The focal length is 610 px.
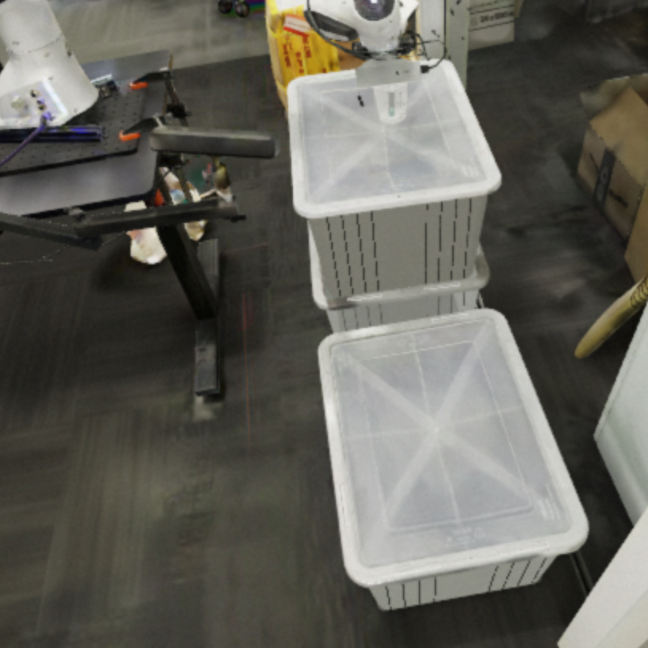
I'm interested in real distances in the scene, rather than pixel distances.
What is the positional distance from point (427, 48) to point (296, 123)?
49.3 cm

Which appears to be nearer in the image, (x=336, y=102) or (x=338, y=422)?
(x=338, y=422)

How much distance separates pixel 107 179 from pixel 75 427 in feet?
2.758

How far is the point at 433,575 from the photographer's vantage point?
1075 mm

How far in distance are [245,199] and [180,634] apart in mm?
1489

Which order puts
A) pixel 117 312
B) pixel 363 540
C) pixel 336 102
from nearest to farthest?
pixel 363 540 < pixel 336 102 < pixel 117 312

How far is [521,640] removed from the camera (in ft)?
4.173

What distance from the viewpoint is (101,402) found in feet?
5.942

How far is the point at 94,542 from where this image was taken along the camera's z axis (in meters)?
1.545

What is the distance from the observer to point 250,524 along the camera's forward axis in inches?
59.63

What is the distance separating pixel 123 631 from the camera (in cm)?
140.4

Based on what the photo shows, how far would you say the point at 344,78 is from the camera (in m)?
1.607

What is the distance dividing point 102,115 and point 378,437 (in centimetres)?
92.7

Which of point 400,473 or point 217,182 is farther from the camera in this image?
point 400,473

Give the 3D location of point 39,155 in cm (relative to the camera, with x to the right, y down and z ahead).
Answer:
(-59.2, -35.3, 128.6)

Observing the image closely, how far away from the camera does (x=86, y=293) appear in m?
2.107

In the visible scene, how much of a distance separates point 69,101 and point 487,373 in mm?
1058

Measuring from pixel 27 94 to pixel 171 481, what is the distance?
3.183 ft

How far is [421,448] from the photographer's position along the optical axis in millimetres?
1245

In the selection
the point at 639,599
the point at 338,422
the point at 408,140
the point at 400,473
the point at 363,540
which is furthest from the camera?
the point at 408,140

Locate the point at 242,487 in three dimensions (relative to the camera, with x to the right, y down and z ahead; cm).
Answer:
(-20.4, 41.6, 157.8)

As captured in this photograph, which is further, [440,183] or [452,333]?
[452,333]

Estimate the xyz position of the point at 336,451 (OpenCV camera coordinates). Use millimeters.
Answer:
(27, 259, 1251)
